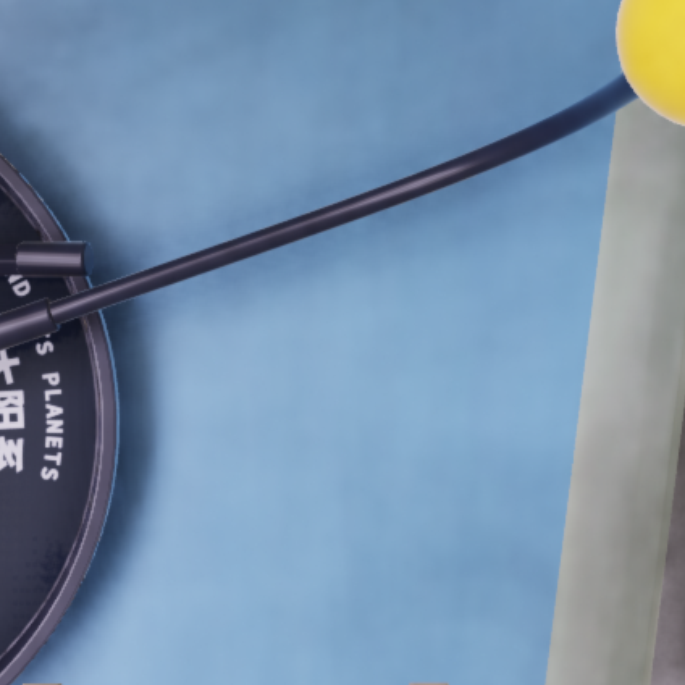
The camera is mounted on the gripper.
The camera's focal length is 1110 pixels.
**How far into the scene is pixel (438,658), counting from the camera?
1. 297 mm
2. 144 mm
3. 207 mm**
3. 207 mm

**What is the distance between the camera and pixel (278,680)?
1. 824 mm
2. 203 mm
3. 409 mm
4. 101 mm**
2. 203 mm

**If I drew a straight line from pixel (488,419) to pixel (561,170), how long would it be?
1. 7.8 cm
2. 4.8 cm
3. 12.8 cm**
2. 4.8 cm

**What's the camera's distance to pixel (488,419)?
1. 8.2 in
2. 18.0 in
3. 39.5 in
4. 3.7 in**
1. 8.2 in

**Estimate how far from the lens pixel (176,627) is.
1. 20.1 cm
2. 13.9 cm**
1. 20.1 cm

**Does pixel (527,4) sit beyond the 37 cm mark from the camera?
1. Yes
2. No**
2. No

